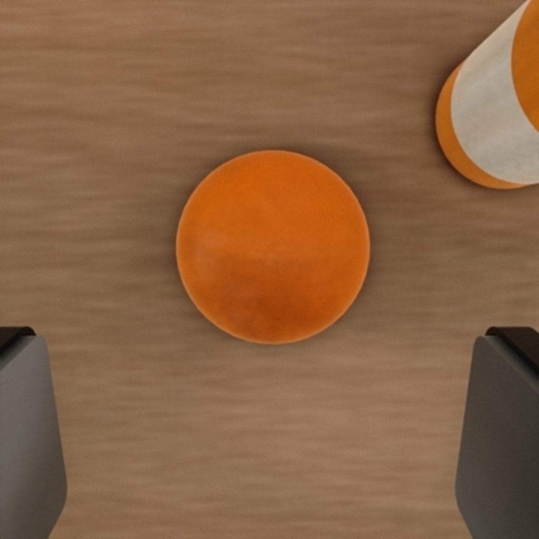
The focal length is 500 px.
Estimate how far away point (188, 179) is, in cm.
15.4
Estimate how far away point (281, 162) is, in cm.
11.6
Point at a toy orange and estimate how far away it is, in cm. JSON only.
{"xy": [255, 252], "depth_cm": 10.7}
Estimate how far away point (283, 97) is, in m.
0.153
